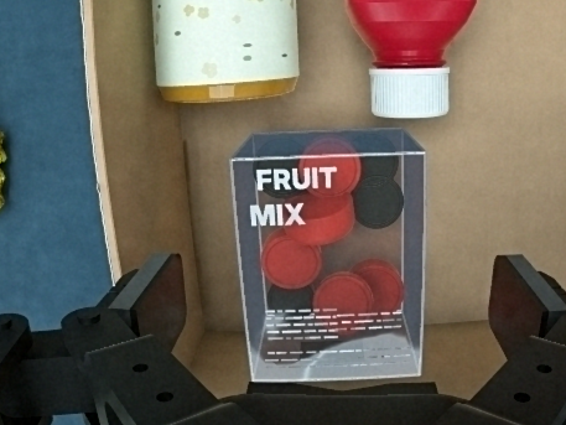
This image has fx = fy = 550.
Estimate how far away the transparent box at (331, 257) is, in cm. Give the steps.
Real size ~ 12.0 cm
Endpoints: (327, 130), (336, 380)
Apparent size = sqrt((336 - 327)**2 + (380 - 130)**2) = 250 px
Depth = focal length * real size / apparent size = 550 * 12.0 / 250 = 26.4 cm
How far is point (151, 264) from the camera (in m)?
0.13
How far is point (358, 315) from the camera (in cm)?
24.0
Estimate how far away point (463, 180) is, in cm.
29.9
